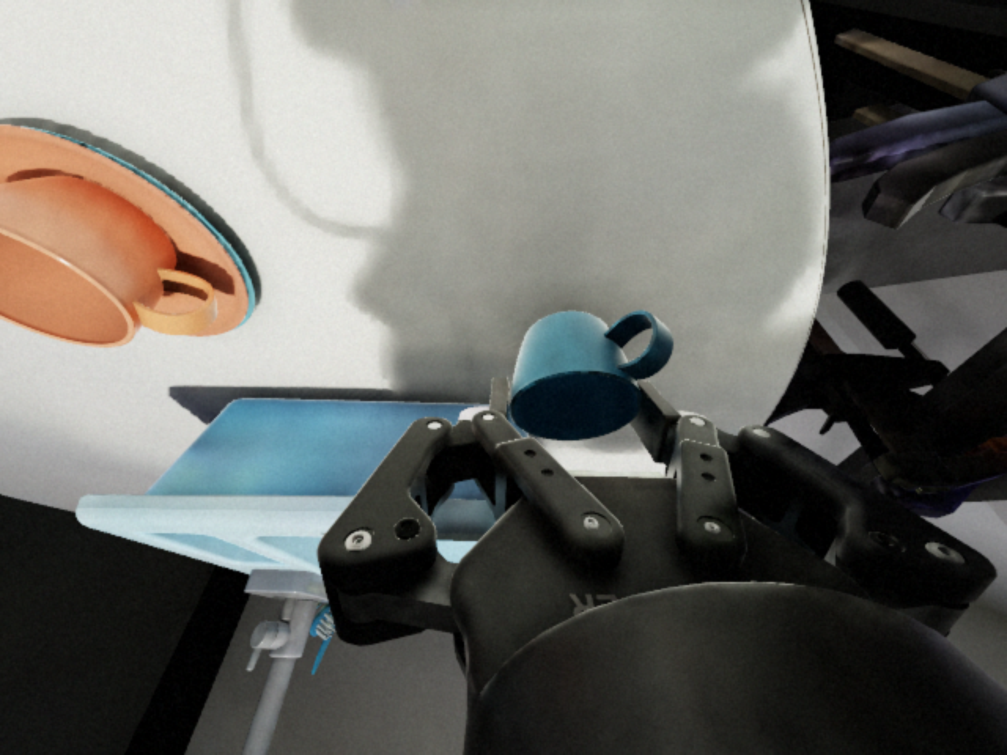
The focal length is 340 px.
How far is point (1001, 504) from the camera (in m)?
0.92
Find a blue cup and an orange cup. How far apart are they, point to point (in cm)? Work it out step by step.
Blue cup: at (549, 400), depth ≈ 18.6 cm
Orange cup: at (74, 238), depth ≈ 11.6 cm
Difference in the image plane ≈ 18.0 cm
Depth difference = 18.6 - 11.6 = 7.0 cm
Distance = √(difference in the image plane² + depth difference²) = √(18.0² + 7.0²) = 19.3 cm
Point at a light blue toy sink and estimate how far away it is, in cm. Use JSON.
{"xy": [250, 548], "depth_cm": 21.7}
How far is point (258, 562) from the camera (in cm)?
26.6
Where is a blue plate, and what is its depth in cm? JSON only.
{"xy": [247, 282], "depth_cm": 16.4}
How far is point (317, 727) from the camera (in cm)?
78.5
